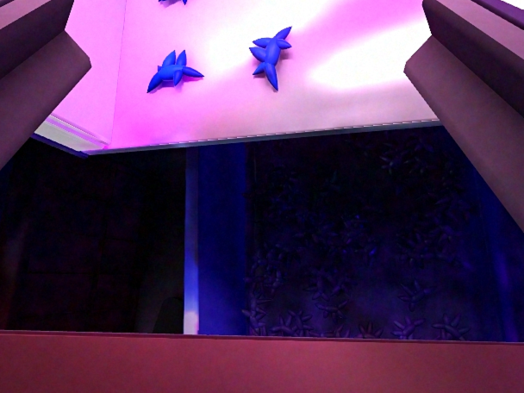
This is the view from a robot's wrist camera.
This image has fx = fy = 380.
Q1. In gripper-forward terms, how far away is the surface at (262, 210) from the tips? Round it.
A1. 28 cm.

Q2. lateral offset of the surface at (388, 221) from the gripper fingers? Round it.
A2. Right: 18 cm.

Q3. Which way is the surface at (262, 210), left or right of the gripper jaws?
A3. Right.

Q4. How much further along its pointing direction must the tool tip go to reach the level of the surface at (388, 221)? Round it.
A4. 24 cm.

